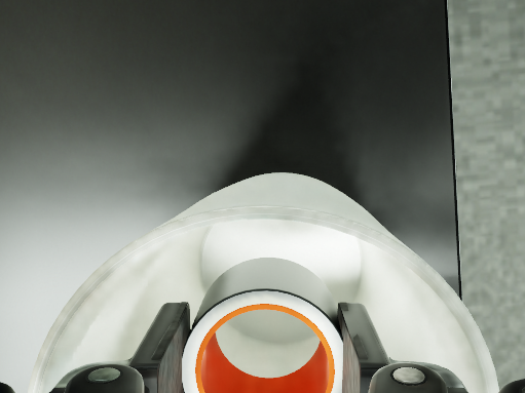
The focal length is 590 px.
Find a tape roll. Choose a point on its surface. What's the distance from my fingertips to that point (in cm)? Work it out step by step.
Where the fingertips would meet: at (266, 341), depth ~ 14.0 cm
Tape roll: at (202, 347), depth ~ 12.5 cm
Forward = object depth - fingertip depth = 12.5 - 14.0 = -1.5 cm
Right of the fingertips ~ -1.3 cm
Down from the fingertips ~ -0.4 cm
Straight-line distance = sqrt(forward**2 + right**2 + down**2) = sqrt((-1.5)**2 + (-1.3)**2 + (-0.4)**2) = 2.0 cm
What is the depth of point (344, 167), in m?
0.211
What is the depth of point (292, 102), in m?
0.209
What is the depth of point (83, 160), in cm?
21.3
